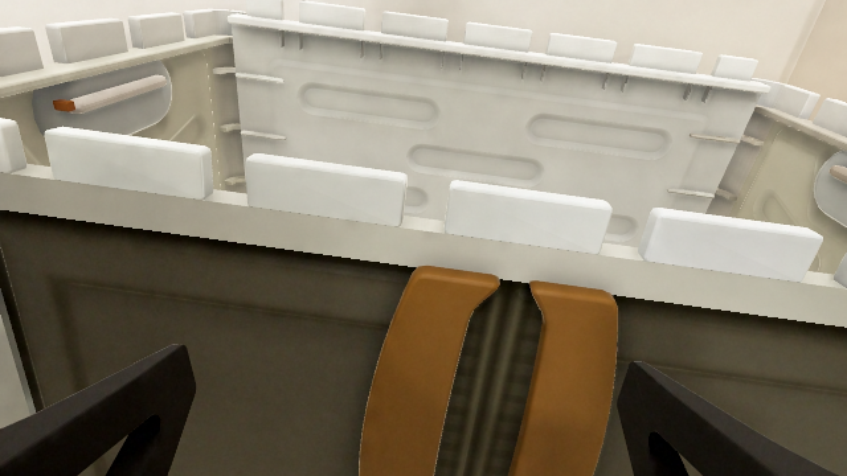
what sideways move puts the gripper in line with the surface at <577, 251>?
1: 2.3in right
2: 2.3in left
1
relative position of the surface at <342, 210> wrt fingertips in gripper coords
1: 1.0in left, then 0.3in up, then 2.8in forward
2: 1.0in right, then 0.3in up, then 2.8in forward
1
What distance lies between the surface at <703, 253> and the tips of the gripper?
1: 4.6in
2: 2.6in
1
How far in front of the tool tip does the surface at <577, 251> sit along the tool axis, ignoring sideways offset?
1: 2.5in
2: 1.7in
1
